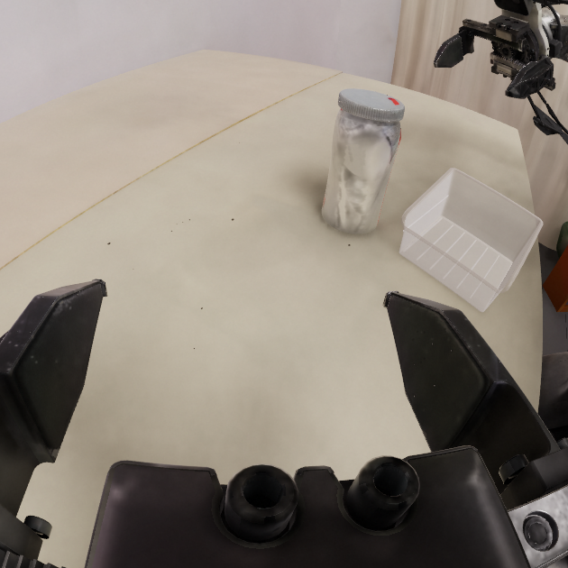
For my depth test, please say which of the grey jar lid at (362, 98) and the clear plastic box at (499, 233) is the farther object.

clear plastic box

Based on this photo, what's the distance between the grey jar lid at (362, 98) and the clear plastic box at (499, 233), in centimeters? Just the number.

17.7

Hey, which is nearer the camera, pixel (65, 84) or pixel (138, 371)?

pixel (138, 371)

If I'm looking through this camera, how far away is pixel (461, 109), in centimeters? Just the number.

62.8

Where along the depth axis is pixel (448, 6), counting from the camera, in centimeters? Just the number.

123.7

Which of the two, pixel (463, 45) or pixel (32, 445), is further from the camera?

pixel (463, 45)

